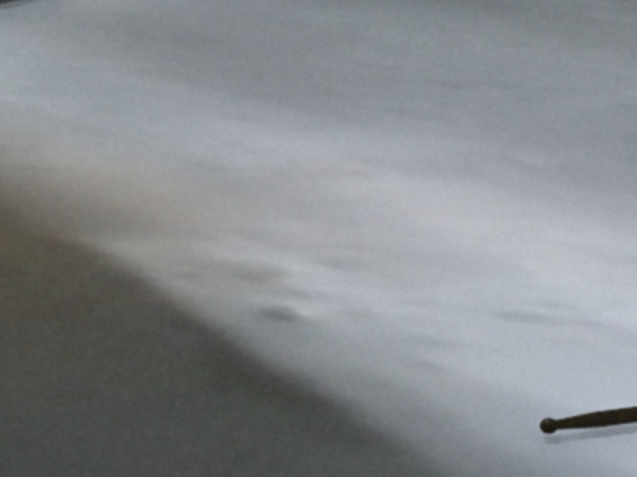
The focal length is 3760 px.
Tell me which of point 559,158 and point 290,393 sits nearer to the lens. Reply in plain English. -> Point 290,393, by the look of it.
So how far away from us is point 107,75 in this picture? Reply in plain English. -> Depth: 619 mm.
Camera-to-point 205,174 range? Reply in plain English. -> Roughly 553 mm.
Point 24,75 is how far from the camera? Reply in plain English. -> Maybe 614 mm.
Compute the depth of point 622,469 in camera coordinates. Reply in plain English. -> Roughly 421 mm.
What's the distance to point 265,68 from the camera position? Reply in plain English. -> Approximately 635 mm.
